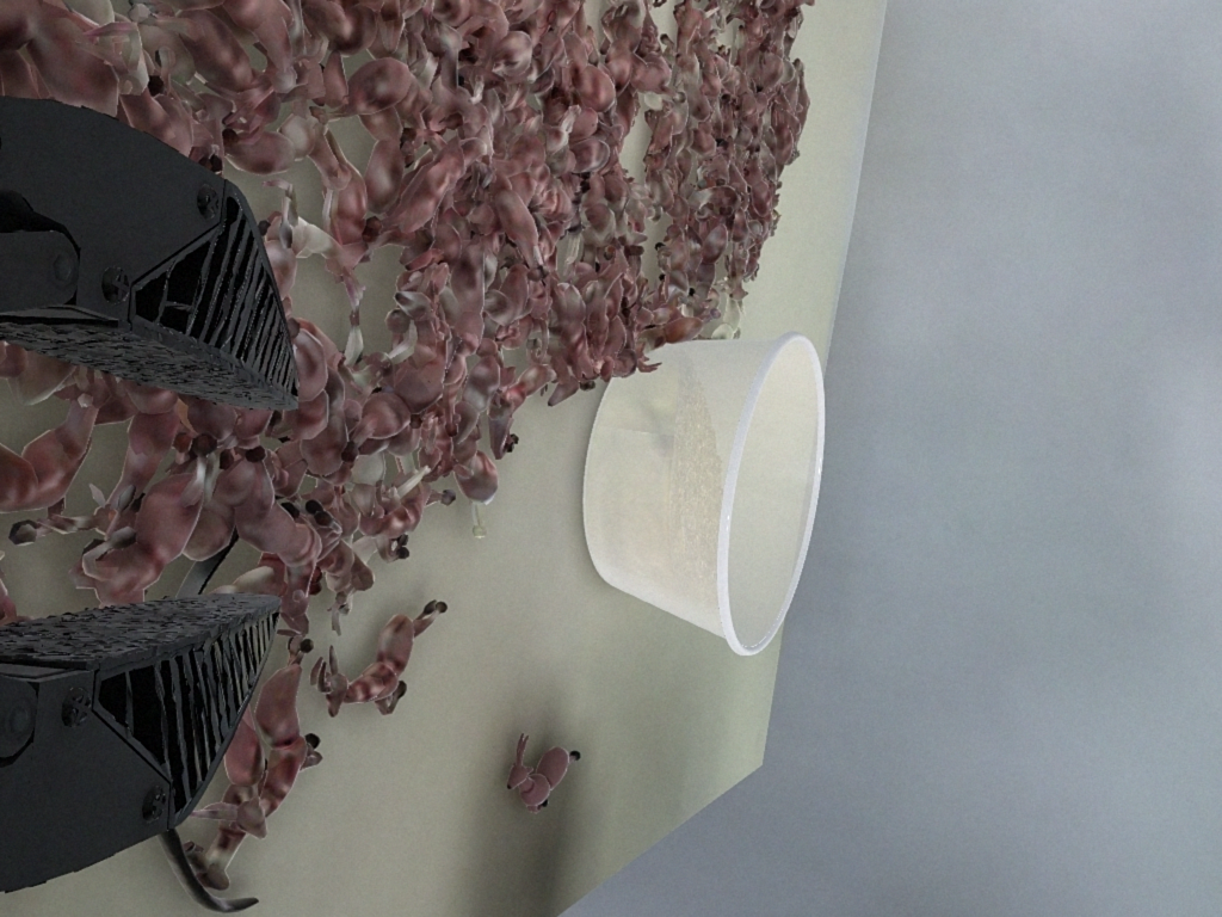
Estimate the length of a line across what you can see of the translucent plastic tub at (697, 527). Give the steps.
Actual size ≈ 12.1 cm
Edge pixels: (682, 618), (722, 339)
Size in pixels = √((722 − 682)² + (618 − 339)²) = 282 px
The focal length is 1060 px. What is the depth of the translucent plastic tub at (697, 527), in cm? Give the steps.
Depth = focal length × actual size / size in pixels = 1060 × 12.1 / 282 = 45.5 cm
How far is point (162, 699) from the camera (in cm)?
14.2
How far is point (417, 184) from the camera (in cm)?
29.3
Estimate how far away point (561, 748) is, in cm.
45.9
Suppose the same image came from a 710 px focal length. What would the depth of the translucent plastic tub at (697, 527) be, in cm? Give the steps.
Depth = focal length × actual size / size in pixels = 710 × 12.1 / 282 = 30.5 cm
